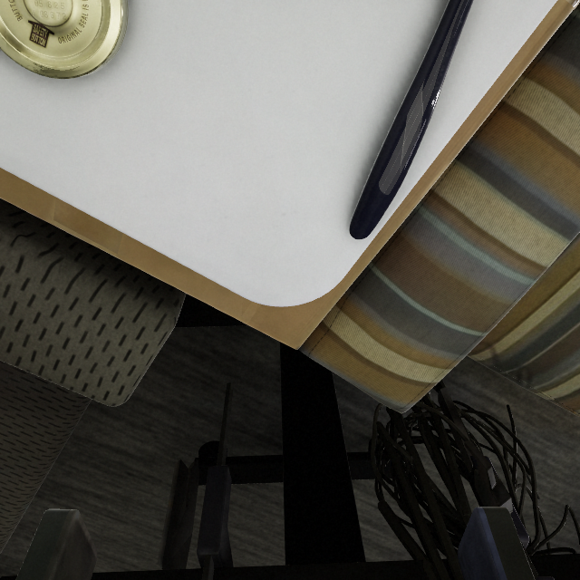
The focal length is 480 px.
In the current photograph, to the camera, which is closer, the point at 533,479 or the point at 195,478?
the point at 533,479

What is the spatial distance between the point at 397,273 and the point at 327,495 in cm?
31.7

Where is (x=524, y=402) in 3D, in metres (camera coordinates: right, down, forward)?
(0.606, 0.292, 1.252)

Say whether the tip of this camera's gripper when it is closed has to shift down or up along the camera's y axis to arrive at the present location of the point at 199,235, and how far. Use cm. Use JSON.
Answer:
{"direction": "up", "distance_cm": 7.9}

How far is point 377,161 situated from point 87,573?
0.699 feet

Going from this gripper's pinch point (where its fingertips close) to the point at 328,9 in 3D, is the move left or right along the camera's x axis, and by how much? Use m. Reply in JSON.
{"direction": "right", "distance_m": 0.021}

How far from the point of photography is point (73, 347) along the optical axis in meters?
0.381

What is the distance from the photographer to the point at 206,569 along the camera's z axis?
353 mm

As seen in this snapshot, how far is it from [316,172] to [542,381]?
0.564m

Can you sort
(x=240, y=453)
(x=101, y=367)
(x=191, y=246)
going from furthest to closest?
(x=240, y=453) → (x=101, y=367) → (x=191, y=246)

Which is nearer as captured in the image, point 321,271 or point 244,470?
point 321,271

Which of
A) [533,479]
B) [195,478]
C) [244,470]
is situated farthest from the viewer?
[244,470]

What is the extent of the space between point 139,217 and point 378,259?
181 mm

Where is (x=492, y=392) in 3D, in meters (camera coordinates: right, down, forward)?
(0.515, 0.262, 1.232)

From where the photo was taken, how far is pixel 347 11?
0.229m

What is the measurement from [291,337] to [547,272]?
0.377 m

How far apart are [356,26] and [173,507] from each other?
39.2 cm

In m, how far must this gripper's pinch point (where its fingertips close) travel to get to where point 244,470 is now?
1.145

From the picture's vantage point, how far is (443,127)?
25.6cm

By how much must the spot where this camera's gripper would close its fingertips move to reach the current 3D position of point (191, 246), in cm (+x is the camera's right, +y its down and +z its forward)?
(-5.4, -7.3, 16.0)

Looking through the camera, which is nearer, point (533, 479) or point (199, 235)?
point (199, 235)

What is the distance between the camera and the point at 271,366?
3.839ft

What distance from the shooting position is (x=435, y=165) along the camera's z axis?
0.300 m

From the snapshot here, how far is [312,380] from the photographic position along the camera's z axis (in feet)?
2.428

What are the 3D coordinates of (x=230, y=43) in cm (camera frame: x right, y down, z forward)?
(-2.9, -11.9, 23.4)

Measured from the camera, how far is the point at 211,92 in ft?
0.801

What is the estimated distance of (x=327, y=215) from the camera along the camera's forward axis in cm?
27.7
